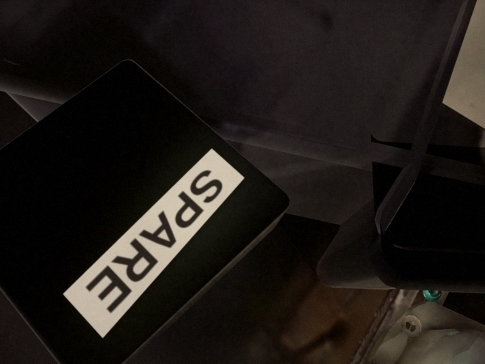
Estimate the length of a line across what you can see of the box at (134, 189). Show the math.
Real size ~ 12.6 cm
Edges: (12, 305), (206, 123)
Apparent size = sqrt((206 - 12)**2 + (305 - 123)**2) = 266 px
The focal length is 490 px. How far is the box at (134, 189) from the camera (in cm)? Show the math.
Depth = focal length * real size / apparent size = 490 * 12.6 / 266 = 23.2 cm
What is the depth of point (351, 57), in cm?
34.7
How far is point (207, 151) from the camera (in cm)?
25.0
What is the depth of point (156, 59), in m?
0.334
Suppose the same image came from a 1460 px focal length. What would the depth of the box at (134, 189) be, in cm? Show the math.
Depth = focal length * real size / apparent size = 1460 * 12.6 / 266 = 69.2 cm
